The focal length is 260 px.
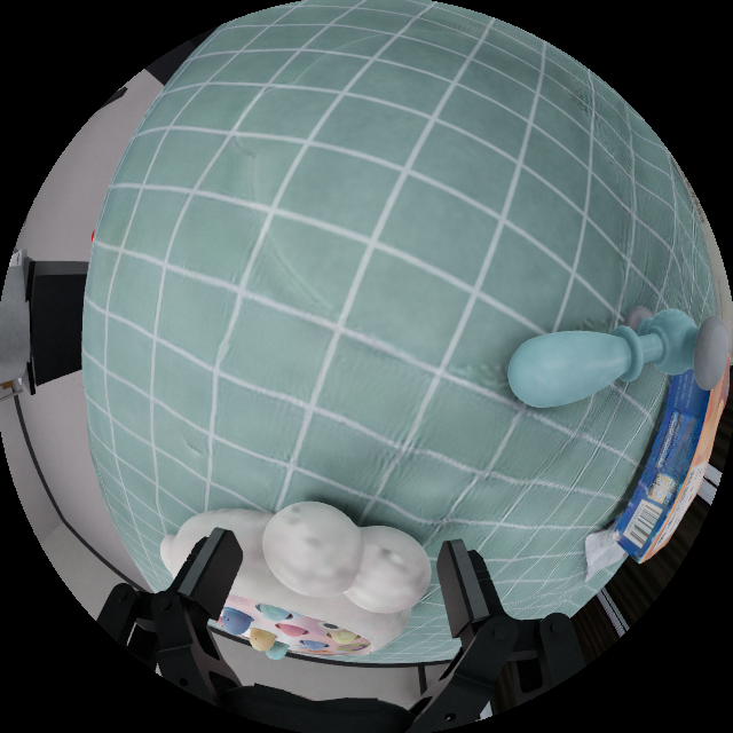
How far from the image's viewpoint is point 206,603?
0.049 meters

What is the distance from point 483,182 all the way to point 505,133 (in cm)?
4.1

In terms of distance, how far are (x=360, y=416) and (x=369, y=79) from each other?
17.6cm

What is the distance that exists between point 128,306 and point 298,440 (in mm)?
123

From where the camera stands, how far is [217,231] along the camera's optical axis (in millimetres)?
91

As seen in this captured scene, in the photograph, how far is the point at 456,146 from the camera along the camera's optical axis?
83mm

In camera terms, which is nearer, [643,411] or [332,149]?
[332,149]

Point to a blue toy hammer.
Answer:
(654,340)

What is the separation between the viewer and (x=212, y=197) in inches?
3.40

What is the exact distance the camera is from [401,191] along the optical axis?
3.56 inches

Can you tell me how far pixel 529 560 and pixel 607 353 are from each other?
7.95 inches

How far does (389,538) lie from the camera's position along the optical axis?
3.99 inches

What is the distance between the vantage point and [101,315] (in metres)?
0.094

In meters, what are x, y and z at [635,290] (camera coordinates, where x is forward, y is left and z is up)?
(0.093, -0.171, 0.048)

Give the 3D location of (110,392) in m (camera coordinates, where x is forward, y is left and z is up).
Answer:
(0.109, 0.170, -0.017)

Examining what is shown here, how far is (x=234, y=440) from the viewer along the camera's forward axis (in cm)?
11.6
